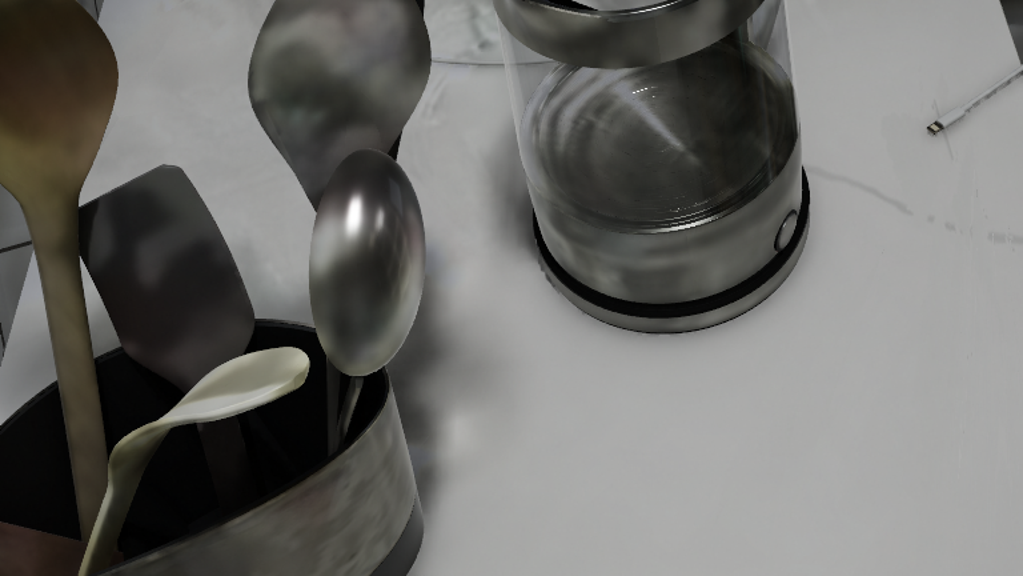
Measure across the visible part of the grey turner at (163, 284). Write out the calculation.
Physical span ≈ 6.1 cm
Edges: (108, 312), (230, 251)
Span in the image = √((230 - 108)² + (312 - 251)²) = 136 px
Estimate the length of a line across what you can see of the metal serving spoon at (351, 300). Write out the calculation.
Physical span ≈ 4.2 cm
Edges: (310, 300), (419, 300)
Span in the image = 419 - 310 = 109 px
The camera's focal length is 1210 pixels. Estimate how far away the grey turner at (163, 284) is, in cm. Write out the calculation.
Distance from the camera = focal length · physical span / span in the image = 1210 · 6.1 / 136 = 54.3 cm
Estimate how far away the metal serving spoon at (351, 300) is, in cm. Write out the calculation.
Distance from the camera = focal length · physical span / span in the image = 1210 · 4.2 / 109 = 46.6 cm
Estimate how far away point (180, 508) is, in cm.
63.8
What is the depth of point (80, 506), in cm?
56.8
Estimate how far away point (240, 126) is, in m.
0.830
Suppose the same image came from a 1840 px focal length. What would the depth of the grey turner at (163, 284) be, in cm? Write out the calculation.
Distance from the camera = focal length · physical span / span in the image = 1840 · 6.1 / 136 = 82.5 cm
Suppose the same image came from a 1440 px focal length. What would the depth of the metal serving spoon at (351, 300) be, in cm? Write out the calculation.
Distance from the camera = focal length · physical span / span in the image = 1440 · 4.2 / 109 = 55.5 cm
